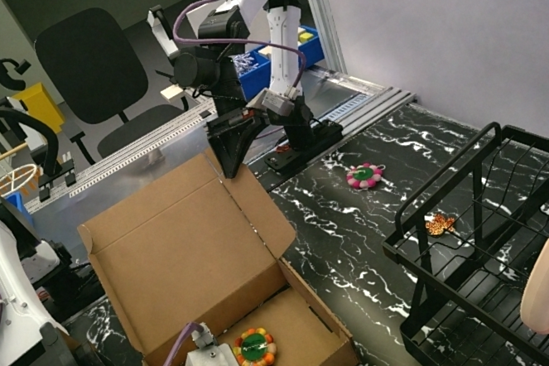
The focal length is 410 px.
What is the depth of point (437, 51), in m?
0.912
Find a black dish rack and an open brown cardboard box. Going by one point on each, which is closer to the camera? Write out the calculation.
Black dish rack: pixel (414, 320), depth ≈ 51.9 cm
Open brown cardboard box: pixel (175, 237), depth ≈ 70.7 cm
Depths: 51.9 < 70.7
Closer: black dish rack
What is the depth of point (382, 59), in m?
1.092
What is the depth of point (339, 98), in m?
1.158
